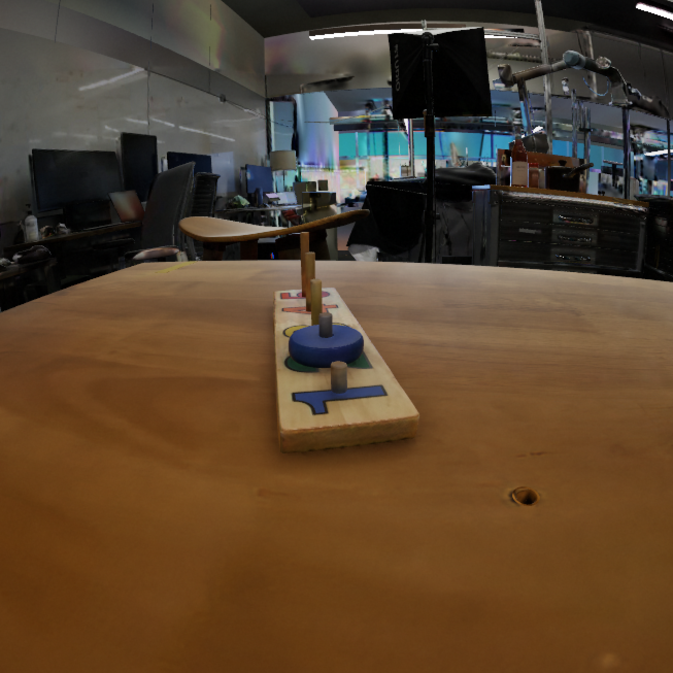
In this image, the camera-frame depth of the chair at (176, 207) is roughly 67.0 inches.
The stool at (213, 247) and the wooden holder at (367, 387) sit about 26.4 inches from each other.
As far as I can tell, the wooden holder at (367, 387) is 6.6 inches from the camera.
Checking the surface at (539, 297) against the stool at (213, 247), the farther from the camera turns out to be the stool at (213, 247).
